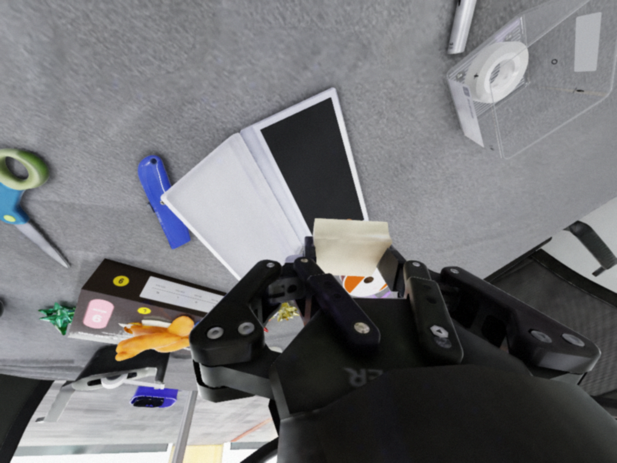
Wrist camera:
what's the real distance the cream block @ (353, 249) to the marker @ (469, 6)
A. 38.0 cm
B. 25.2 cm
B. 25.2 cm
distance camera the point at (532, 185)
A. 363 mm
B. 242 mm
A. 363 mm
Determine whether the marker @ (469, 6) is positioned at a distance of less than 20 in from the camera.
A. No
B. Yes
B. Yes
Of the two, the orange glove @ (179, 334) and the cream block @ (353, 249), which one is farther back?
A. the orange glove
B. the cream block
A. the orange glove
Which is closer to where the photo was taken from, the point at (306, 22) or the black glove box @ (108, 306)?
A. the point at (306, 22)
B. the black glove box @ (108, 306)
A. the point at (306, 22)
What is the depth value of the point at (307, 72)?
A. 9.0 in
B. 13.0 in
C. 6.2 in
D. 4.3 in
A. 9.0 in
